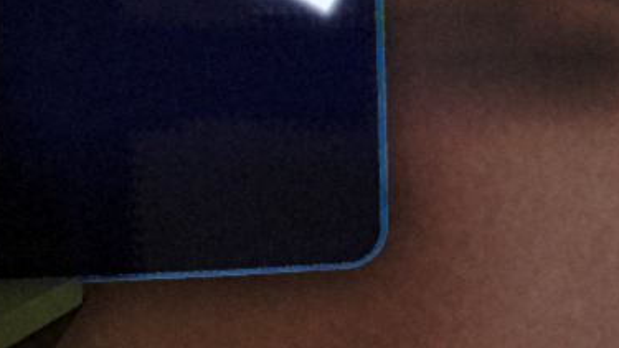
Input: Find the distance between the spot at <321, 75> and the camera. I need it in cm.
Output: 15.0
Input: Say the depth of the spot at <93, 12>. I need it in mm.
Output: 148
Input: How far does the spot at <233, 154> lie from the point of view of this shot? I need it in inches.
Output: 6.0
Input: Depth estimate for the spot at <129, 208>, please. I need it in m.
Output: 0.153
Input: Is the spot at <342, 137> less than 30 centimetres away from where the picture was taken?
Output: yes
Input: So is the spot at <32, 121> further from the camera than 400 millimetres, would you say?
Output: no
